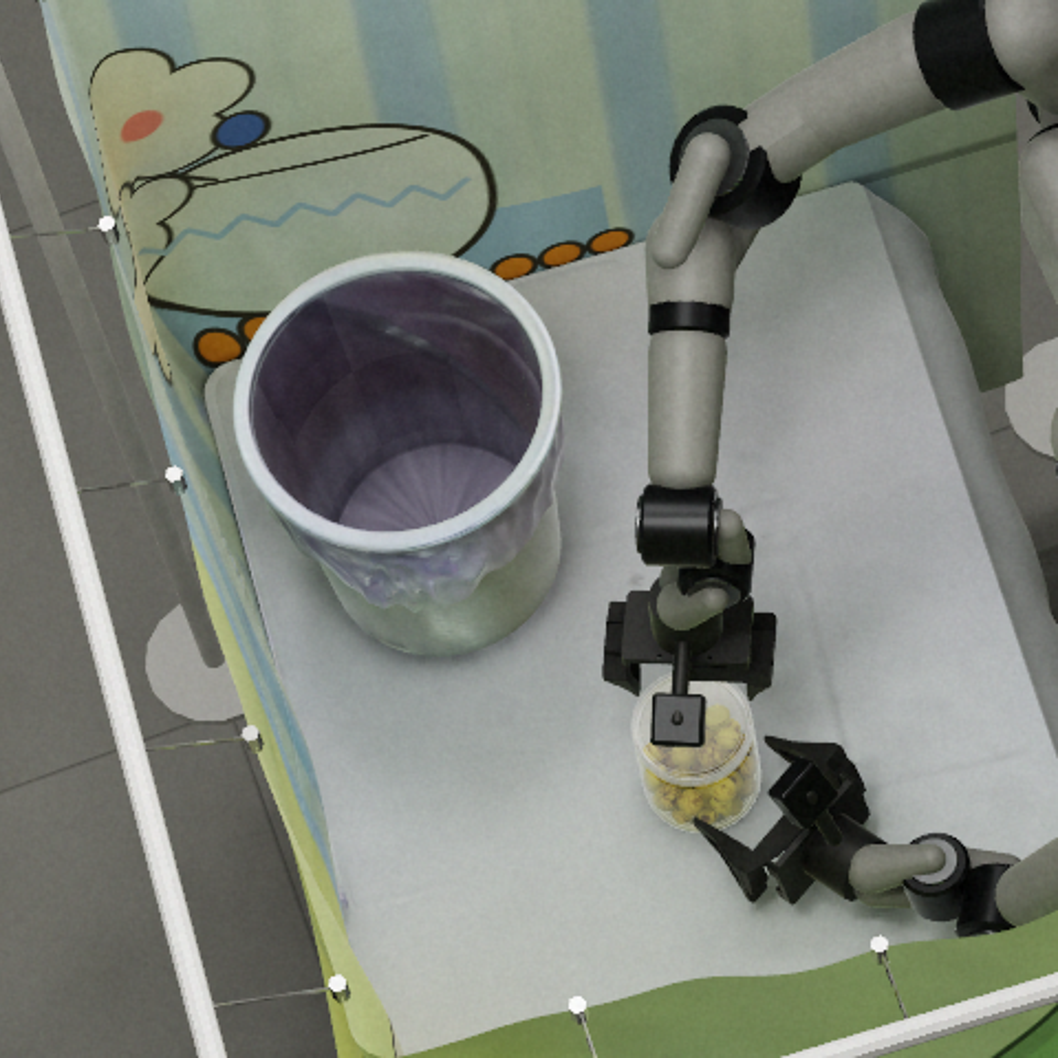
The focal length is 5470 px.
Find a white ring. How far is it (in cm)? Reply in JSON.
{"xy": [307, 523], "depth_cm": 435.7}
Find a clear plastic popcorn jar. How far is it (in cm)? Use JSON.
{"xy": [719, 801], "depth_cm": 446.4}
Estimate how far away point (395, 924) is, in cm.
452.6
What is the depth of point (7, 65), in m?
5.789
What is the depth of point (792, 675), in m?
4.573
